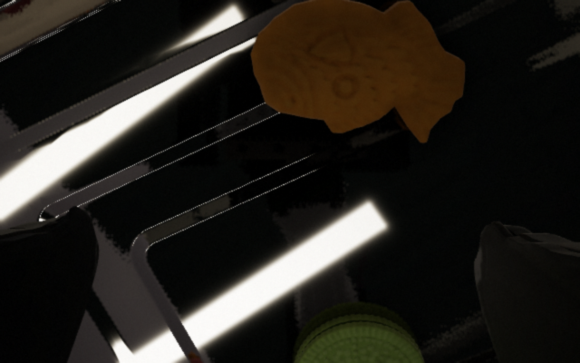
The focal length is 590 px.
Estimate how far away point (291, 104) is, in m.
0.16
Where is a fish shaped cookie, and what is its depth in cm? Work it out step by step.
Location: (390, 59)
Opposite edges: (251, 53), (464, 76)
Span in pixels = √((464 − 251)² + (76 − 53)²) = 214 px
Actual span ≈ 5.8 cm
Distance from the camera = focal length × actual span ÷ span in pixels = 590 × 5.8 ÷ 214 = 16.0 cm
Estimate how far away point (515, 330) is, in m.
0.09
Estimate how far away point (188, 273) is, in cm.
19.1
